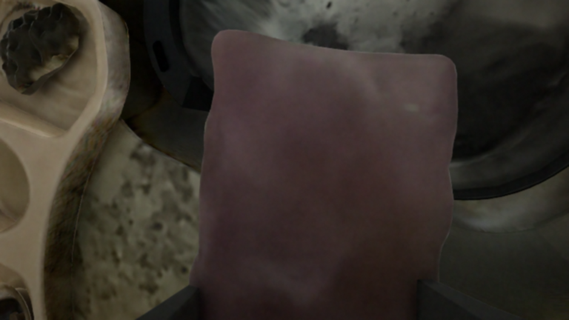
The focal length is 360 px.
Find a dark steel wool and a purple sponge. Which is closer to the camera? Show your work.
Dark steel wool: at (34, 55), depth ≈ 20.9 cm
Purple sponge: at (299, 158), depth ≈ 9.0 cm
Comparison: 9.0 < 20.9
Closer to the camera: purple sponge
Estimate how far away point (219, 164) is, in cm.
9.1
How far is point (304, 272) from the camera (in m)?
0.09
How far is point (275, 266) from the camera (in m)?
0.09
